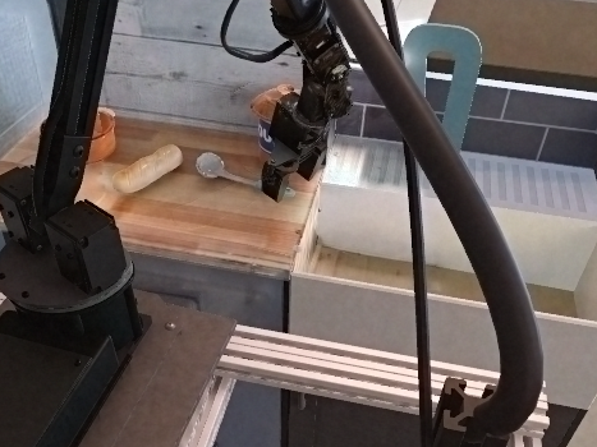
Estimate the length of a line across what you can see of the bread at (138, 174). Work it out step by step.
Actual span ≈ 9.7 cm
Edge pixels: (114, 188), (181, 151)
Span in pixels = √((181 − 114)² + (188 − 151)²) = 77 px
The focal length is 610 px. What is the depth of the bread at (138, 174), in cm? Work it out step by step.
Distance = focal length × actual span / span in pixels = 610 × 9.7 / 77 = 76.8 cm
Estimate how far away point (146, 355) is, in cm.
46.6
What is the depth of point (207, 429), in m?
0.454
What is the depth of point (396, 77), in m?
0.190
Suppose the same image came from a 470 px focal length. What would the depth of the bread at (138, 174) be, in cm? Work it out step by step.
Distance = focal length × actual span / span in pixels = 470 × 9.7 / 77 = 59.2 cm
